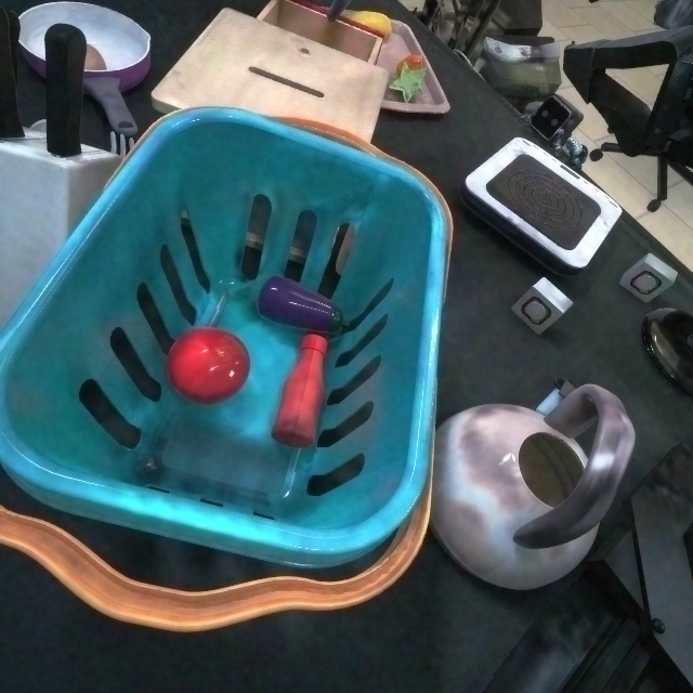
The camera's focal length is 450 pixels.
The teal basket located at (211, 148) or the white toy stove located at (543, 201): which one is farther away from the camera? Use a full sentence. Between the white toy stove located at (543, 201) and the teal basket located at (211, 148), the one that lies farther from the camera is the white toy stove.
Which object, the red ball located at (220, 368) or the toy eggplant located at (312, 315), has more distance to the camera? Use a full sentence. Of the red ball located at (220, 368) and the toy eggplant located at (312, 315), the more distant from the viewpoint is the toy eggplant.
How far is point (463, 471) beyond the toy knife located at (67, 70) as seen from the camera? Use a full sentence. The camera's distance to point (463, 471) is greater than its distance to the toy knife located at (67, 70) by 78 mm.
What is the distance between the camera and point (154, 142)? Use a full sentence. Relative to the camera, point (154, 142) sits at a depth of 241 mm.
